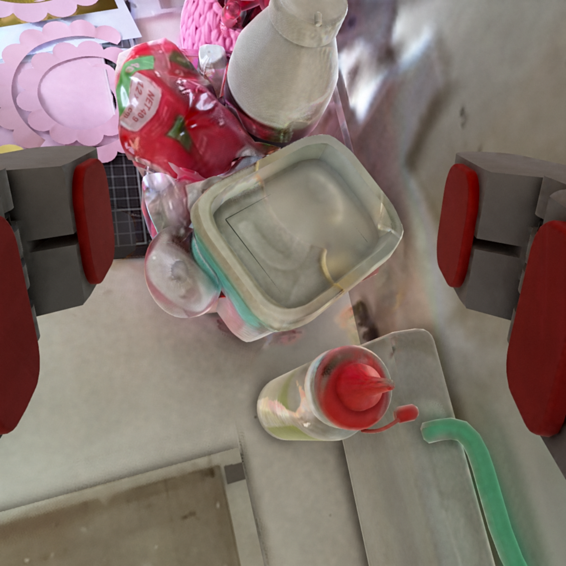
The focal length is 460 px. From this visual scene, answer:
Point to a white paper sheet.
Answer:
(119, 16)

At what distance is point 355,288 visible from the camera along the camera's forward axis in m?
0.402

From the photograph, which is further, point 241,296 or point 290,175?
point 290,175

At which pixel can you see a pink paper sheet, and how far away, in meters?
[69,100], 0.392 meters

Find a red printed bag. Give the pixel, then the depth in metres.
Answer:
(211, 137), 0.295 metres

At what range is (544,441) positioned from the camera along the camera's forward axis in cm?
7.1

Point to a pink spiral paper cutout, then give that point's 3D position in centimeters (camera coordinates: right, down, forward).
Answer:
(89, 138), at (-16.1, -12.1, 38.5)

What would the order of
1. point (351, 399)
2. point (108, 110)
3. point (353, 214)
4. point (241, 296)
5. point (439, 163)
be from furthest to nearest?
point (108, 110) > point (353, 214) > point (439, 163) > point (241, 296) > point (351, 399)

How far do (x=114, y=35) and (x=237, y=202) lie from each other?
26.0cm

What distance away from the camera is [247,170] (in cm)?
26.7

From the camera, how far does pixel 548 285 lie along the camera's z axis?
6.8cm

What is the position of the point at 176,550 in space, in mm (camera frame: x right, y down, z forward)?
(-71, 177, 306)

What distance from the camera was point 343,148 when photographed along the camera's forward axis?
0.292m

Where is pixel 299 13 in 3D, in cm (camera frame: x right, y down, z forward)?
(0.8, -13.3, 22.9)

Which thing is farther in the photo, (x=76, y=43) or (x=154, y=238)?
(x=76, y=43)

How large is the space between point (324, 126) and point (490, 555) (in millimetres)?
322

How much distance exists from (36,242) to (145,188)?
0.207 meters

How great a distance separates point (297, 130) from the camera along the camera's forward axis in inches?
11.48

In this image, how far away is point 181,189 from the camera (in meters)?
0.285

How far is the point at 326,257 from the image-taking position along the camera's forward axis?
11.08 inches

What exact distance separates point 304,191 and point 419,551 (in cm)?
22.6
